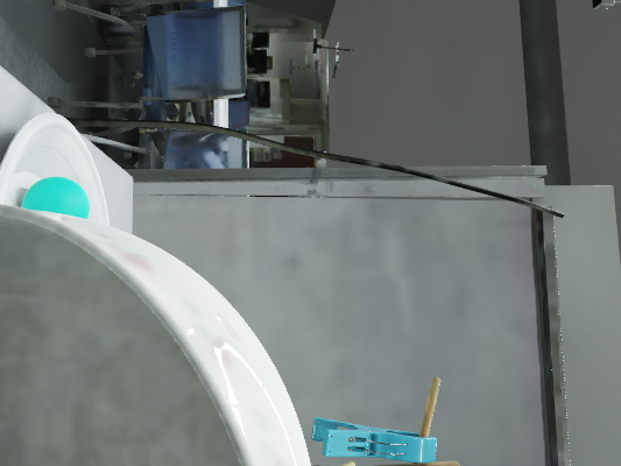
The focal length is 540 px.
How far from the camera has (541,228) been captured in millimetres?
1316

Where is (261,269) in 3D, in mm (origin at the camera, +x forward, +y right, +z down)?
(1254, -114, 84)

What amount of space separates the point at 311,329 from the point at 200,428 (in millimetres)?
1073

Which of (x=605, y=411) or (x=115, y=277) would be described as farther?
(x=605, y=411)

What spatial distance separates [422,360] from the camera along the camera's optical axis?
128.0cm

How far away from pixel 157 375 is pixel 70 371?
0.132ft

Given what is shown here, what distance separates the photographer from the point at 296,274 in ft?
4.141

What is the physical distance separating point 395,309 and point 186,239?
513mm

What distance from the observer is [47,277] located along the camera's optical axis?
0.195 meters

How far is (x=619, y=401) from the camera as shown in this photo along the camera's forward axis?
132.1 cm

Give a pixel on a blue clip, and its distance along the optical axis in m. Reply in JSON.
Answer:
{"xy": [332, 440], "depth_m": 0.497}

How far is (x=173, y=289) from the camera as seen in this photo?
0.414ft

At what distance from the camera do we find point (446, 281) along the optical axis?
4.267 feet

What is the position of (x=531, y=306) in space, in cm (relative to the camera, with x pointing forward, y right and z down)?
(131.9, 53.5, 17.8)

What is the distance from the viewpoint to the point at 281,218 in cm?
126.8

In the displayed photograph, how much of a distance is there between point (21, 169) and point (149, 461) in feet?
0.719

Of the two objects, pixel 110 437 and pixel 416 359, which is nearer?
pixel 110 437

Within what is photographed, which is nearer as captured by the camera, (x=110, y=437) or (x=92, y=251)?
(x=92, y=251)
